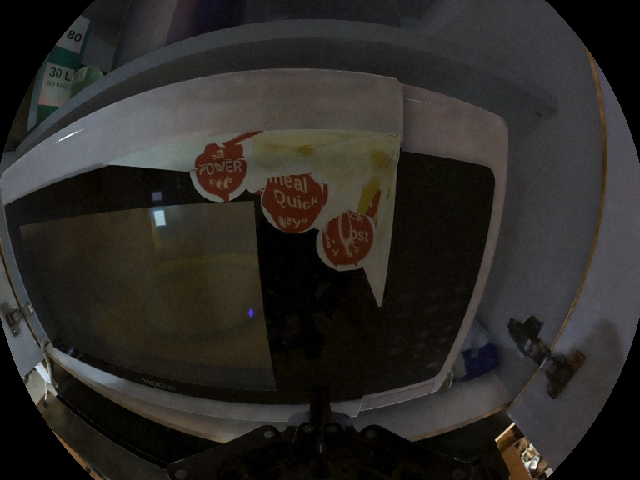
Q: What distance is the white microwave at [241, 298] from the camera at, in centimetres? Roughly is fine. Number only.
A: 12
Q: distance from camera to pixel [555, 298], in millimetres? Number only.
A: 141
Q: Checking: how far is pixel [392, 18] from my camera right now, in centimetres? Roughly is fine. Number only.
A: 18
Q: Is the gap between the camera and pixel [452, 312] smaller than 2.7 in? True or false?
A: false
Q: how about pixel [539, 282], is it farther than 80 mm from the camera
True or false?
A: true
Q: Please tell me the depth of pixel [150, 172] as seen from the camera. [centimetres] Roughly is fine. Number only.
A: 9
